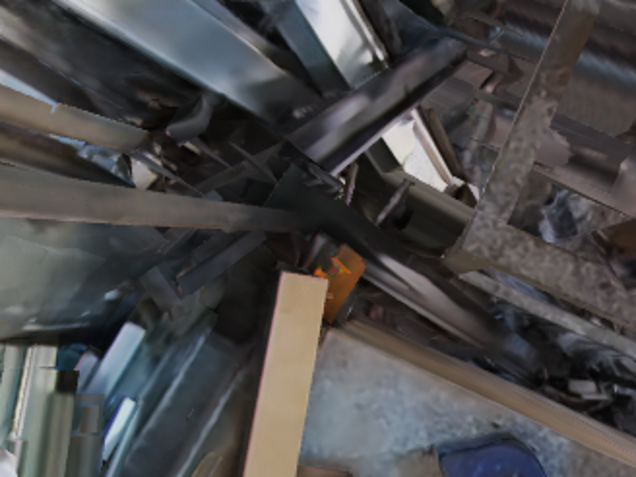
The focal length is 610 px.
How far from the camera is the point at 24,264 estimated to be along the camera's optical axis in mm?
435

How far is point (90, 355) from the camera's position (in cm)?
55.7

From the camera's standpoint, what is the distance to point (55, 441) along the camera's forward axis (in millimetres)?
477

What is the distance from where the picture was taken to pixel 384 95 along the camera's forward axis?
29.48 inches

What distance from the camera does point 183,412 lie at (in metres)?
0.57

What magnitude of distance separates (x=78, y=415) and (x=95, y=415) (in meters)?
0.02

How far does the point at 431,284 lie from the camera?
769mm

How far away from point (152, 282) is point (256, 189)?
137mm

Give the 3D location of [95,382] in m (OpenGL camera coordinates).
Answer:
(-0.198, -0.127, -0.556)

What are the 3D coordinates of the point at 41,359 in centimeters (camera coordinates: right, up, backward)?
(-22.0, -9.6, -49.7)

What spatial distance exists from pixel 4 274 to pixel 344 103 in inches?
16.44

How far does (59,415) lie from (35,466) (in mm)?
39

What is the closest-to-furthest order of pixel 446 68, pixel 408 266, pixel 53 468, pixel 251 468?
1. pixel 53 468
2. pixel 251 468
3. pixel 408 266
4. pixel 446 68

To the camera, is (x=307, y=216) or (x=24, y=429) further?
(x=307, y=216)

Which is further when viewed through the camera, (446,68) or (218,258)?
(446,68)

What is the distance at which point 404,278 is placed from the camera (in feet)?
2.40

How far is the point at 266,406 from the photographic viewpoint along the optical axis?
523 millimetres
